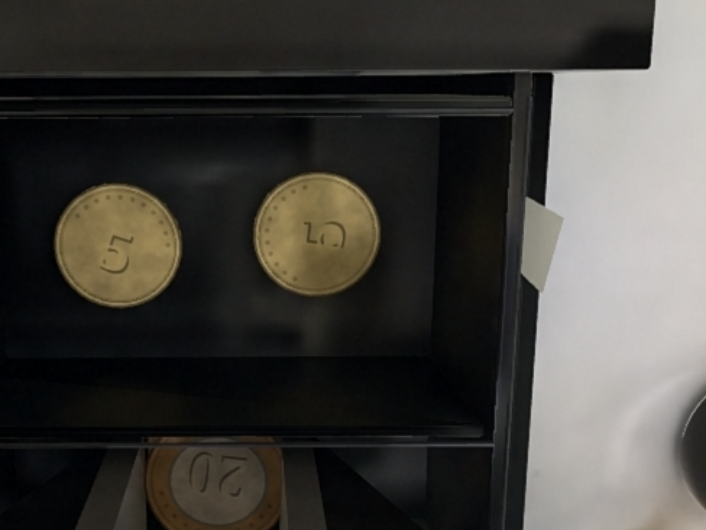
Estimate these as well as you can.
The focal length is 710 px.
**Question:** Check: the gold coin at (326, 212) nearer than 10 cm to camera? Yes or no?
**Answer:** No

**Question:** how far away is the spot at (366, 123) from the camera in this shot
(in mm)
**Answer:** Roughly 148 mm

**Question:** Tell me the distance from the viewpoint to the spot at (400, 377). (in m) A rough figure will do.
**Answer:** Roughly 0.15 m

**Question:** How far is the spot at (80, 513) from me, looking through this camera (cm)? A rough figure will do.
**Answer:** Roughly 11 cm

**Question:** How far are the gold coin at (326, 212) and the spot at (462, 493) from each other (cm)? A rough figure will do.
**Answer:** Roughly 6 cm

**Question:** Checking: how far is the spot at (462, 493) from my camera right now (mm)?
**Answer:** Roughly 144 mm

